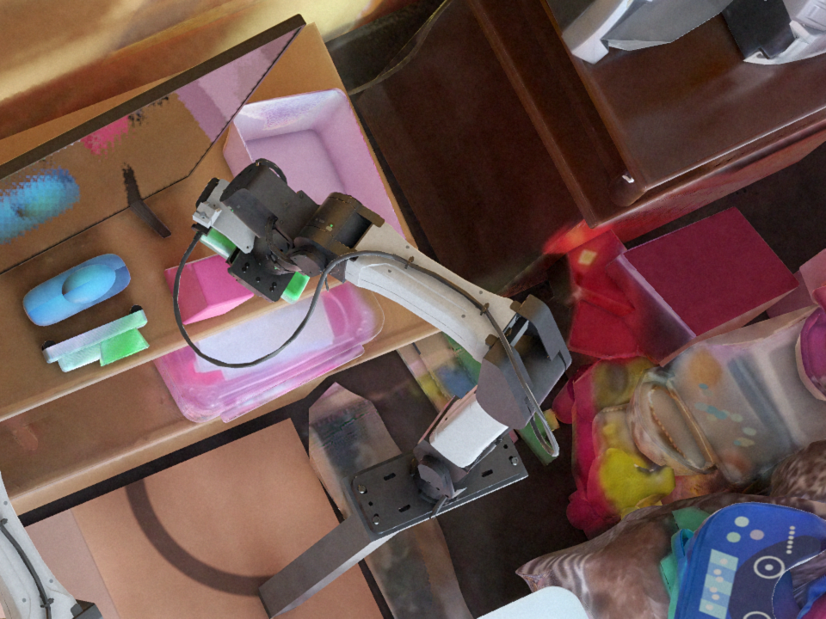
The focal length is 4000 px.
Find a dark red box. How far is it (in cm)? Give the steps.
Position in the image: (662, 272)
Endpoints: (623, 318), (769, 246)
Size in the image = sqrt((769 - 623)^2 + (318 - 246)^2) = 163 px
Physical size ≈ 21.4 cm
Distance = focal length * physical size / size in the image = 4000 * 21.4 / 163 = 525.2 cm
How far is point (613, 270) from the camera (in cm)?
519.8
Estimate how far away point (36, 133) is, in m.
4.570
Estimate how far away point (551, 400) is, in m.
5.390
